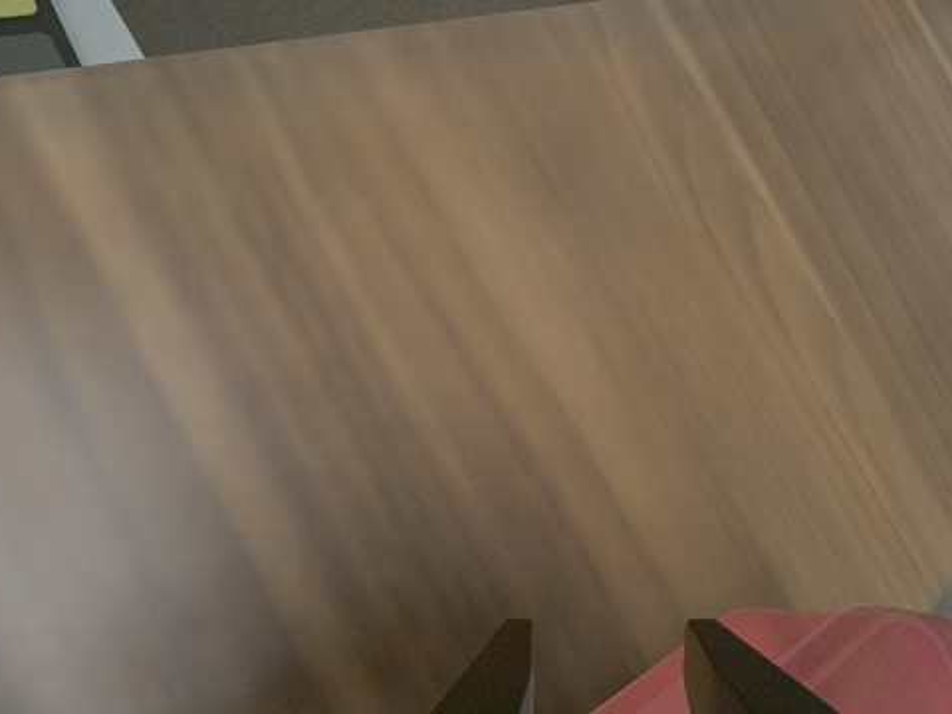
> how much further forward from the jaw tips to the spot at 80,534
About 1.0 centimetres
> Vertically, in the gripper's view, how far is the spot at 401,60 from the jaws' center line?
Up by 10.3 centimetres
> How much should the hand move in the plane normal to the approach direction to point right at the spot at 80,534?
Left by 8.3 centimetres; up by 1.3 centimetres
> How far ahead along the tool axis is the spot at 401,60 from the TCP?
About 8.2 centimetres
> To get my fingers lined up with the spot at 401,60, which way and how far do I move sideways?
Left by 4.4 centimetres
